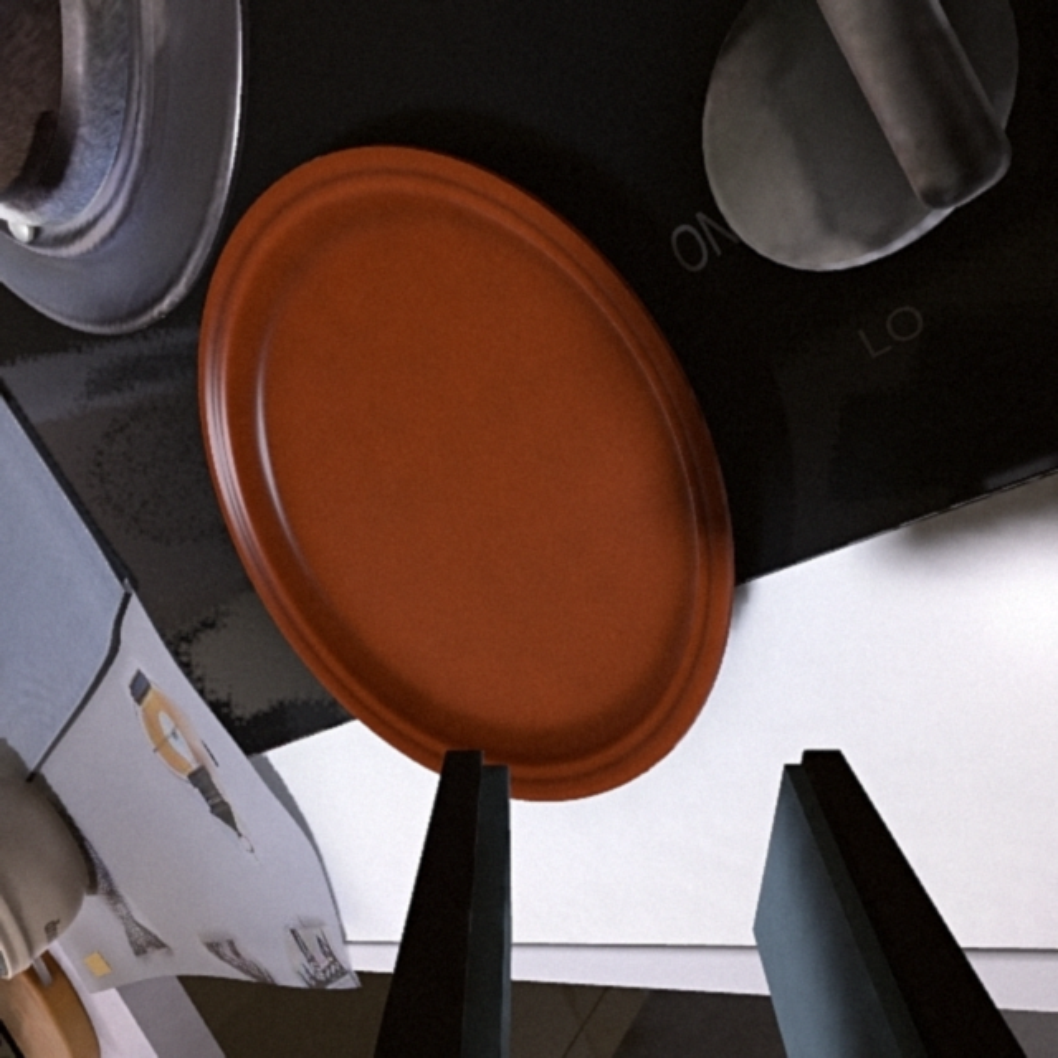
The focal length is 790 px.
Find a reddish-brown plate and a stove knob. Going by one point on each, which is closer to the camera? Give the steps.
Reddish-brown plate: pixel (481, 569), depth ≈ 18.5 cm
Stove knob: pixel (890, 85), depth ≈ 8.3 cm
Compare the depths: 8.3 < 18.5
Closer: stove knob
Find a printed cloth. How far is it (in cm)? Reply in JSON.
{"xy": [144, 829], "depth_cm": 42.6}
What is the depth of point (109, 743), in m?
0.409
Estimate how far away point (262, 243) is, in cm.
17.5
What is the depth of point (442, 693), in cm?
21.2
